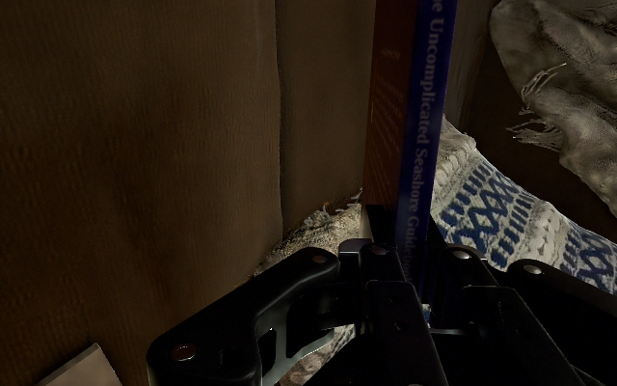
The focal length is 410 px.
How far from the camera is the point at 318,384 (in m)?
0.079

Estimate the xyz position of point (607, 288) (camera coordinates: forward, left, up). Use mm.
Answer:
(475, -346, -110)

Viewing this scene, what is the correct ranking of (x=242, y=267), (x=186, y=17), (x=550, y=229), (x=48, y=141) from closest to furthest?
(x=48, y=141) → (x=186, y=17) → (x=242, y=267) → (x=550, y=229)

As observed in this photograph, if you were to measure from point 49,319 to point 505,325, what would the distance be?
0.271 meters

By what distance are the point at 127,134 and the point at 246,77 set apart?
107 mm

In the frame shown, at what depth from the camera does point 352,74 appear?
42.1 centimetres

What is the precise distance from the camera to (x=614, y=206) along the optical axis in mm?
715

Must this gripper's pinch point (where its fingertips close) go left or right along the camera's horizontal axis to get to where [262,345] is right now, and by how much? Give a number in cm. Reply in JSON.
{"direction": "left", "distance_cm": 4.7}

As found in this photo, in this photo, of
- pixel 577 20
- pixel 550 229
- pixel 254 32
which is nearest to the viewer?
pixel 254 32

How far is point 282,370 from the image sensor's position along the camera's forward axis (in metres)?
0.110

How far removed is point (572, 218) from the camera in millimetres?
788

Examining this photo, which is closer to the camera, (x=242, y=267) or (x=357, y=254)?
(x=357, y=254)

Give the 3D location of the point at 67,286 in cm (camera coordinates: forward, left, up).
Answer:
(25.6, 15.0, -5.8)

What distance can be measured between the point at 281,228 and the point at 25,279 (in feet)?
0.763

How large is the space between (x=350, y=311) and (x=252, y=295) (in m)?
0.035

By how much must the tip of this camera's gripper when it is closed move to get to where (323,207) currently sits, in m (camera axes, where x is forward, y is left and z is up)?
(0.287, 0.018, -0.002)

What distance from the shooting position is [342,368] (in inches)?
3.25

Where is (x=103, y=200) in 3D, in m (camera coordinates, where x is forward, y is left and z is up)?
(0.251, 0.125, -0.004)

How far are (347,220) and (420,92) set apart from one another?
30.7 cm

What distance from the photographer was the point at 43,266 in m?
0.240

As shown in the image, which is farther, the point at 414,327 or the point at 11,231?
the point at 11,231

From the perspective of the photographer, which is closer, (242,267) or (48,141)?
(48,141)

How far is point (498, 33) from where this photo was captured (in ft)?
2.216

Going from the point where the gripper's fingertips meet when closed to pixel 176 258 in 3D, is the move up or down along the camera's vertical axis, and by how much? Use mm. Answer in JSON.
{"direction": "down", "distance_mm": 35}

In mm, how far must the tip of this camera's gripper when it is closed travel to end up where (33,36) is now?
194

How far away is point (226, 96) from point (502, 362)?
26.8 cm

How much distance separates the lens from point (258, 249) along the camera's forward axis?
399 mm
